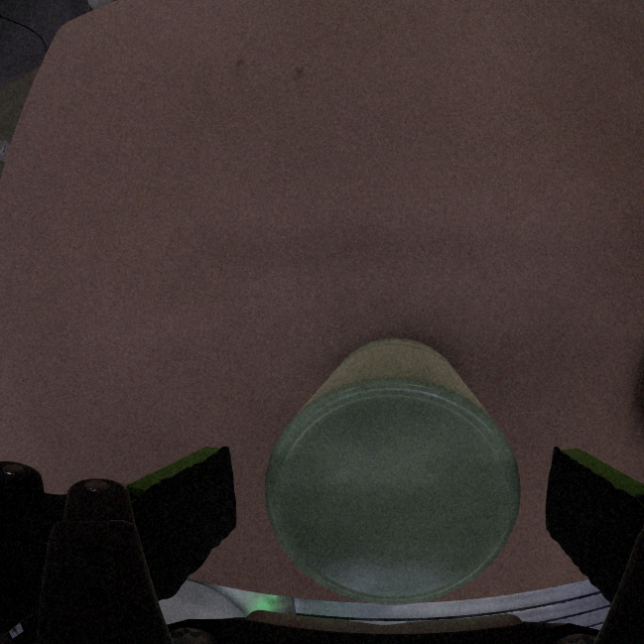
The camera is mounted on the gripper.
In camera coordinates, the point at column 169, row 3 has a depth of 31.6 centimeters.
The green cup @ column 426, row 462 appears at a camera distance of 9.0 centimeters.
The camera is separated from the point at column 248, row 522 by 26.4 centimeters.
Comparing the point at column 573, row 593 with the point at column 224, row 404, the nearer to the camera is the point at column 224, row 404.
